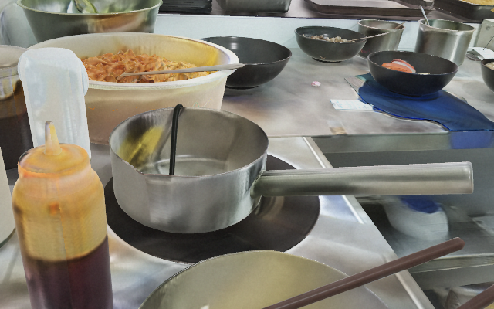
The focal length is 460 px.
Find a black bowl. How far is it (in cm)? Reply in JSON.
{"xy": [423, 85], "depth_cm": 96.7}
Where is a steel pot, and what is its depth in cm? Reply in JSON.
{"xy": [213, 171], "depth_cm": 66.7}
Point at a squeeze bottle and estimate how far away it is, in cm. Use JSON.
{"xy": [61, 232], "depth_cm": 34.3}
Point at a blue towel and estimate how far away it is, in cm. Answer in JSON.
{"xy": [387, 101], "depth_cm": 99.1}
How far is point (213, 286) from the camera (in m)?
0.39
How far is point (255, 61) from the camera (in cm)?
111.0
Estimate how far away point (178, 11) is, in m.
1.26
